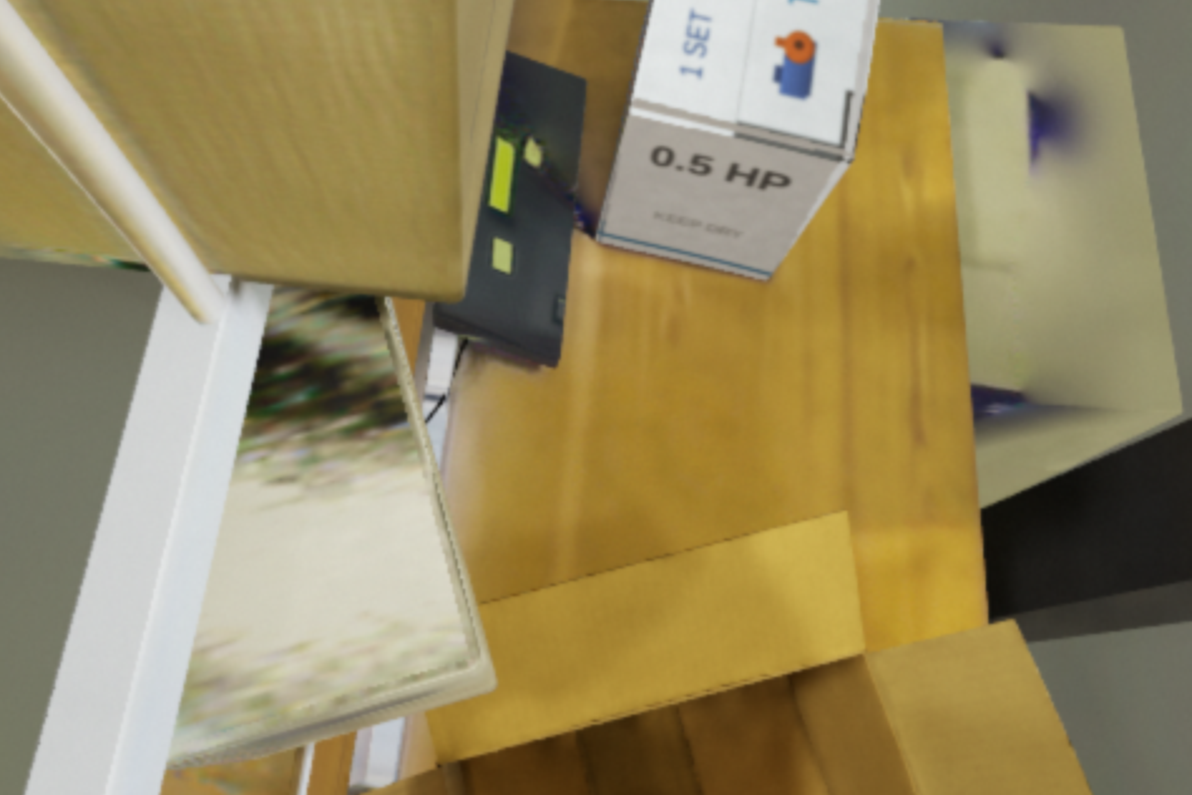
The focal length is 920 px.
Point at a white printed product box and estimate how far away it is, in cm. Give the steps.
Position in the image: (753, 96)
Endpoints: (636, 49), (864, 100)
Span in the image = √((864 - 636)² + (100 - 49)²) = 234 px
True span ≈ 19.7 cm
Depth = focal length × true span / span in the image = 920 × 19.7 / 234 = 77.5 cm
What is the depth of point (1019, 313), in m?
1.138
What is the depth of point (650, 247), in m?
0.996
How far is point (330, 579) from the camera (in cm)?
29.5
